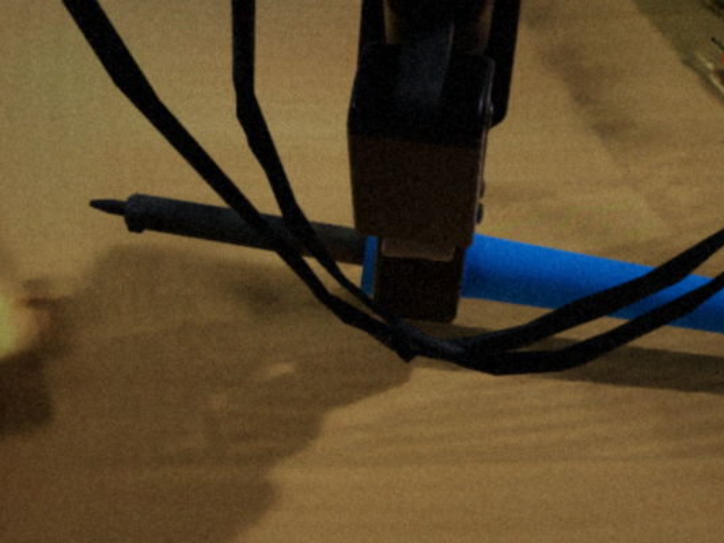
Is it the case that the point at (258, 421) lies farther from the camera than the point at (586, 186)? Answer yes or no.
No
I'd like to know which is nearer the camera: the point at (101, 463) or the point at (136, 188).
The point at (101, 463)
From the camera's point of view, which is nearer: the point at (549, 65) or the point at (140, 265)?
The point at (140, 265)
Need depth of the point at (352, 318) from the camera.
13.1 in
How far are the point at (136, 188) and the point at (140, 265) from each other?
1.4 in
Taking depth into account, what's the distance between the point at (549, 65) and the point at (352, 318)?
10.0 in
